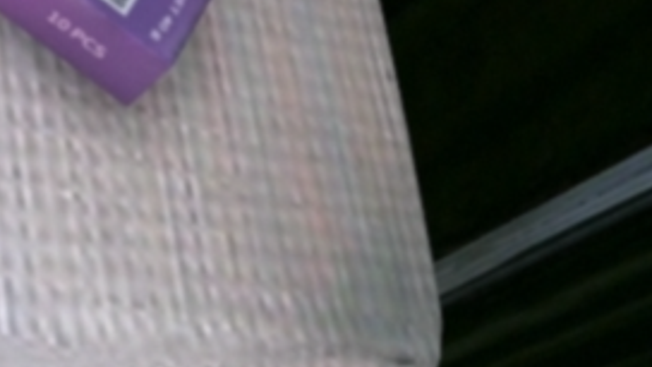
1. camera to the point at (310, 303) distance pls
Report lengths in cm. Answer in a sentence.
It's about 51.8cm away.
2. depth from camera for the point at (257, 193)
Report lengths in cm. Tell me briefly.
Maybe 52.4cm.
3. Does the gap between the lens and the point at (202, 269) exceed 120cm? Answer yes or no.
no
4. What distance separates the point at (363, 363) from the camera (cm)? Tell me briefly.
Estimated at 52.2cm.
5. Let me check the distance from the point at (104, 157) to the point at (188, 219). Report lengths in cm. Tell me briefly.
Estimated: 3.9cm.
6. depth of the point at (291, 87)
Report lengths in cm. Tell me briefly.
Estimated at 55.6cm.
